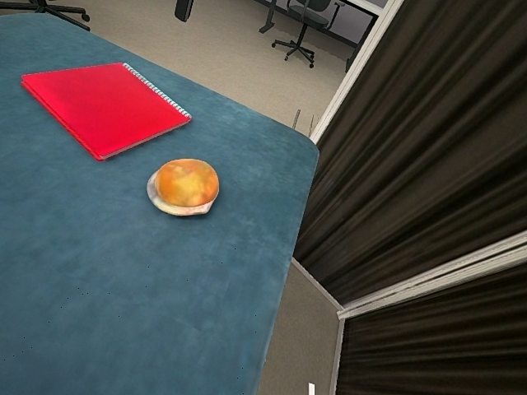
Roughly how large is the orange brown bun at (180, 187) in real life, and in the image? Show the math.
True span ≈ 9.2 cm
Endpoints: (147, 187), (218, 187)
Apparent span = 218 - 147 = 71 px
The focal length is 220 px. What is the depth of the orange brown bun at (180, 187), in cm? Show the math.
Depth = focal length × true span / apparent span = 220 × 9.2 / 71 = 28.5 cm
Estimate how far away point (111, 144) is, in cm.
32.5
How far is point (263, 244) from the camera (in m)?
0.312
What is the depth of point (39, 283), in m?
0.214
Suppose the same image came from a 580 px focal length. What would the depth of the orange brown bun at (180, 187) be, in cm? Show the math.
Depth = focal length × true span / apparent span = 580 × 9.2 / 71 = 75.2 cm
